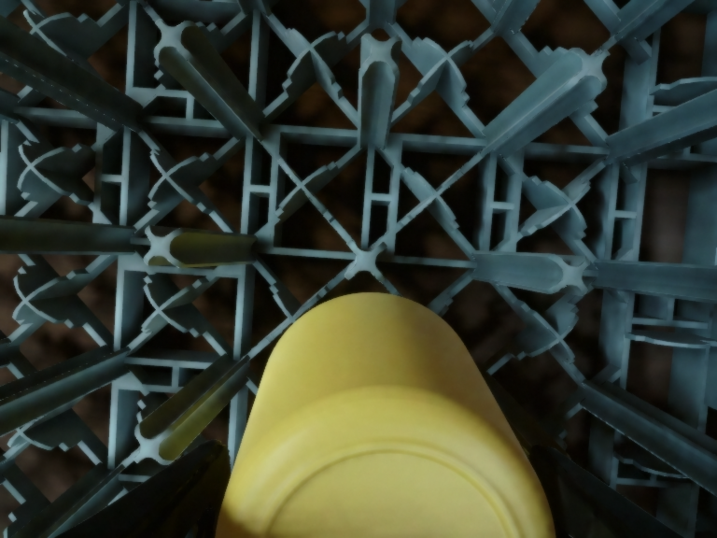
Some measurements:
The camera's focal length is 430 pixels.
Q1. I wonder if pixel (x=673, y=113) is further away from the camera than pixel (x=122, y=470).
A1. no

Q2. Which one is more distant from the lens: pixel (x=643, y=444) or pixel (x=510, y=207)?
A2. pixel (x=510, y=207)

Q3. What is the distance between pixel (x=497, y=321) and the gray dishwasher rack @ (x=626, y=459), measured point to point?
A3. 7.6 centimetres

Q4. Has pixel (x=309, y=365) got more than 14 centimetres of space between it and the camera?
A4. no

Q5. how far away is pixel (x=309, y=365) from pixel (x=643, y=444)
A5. 12.7 centimetres

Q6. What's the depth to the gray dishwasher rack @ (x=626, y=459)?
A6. 18.1 centimetres

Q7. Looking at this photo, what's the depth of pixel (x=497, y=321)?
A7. 20.5 centimetres

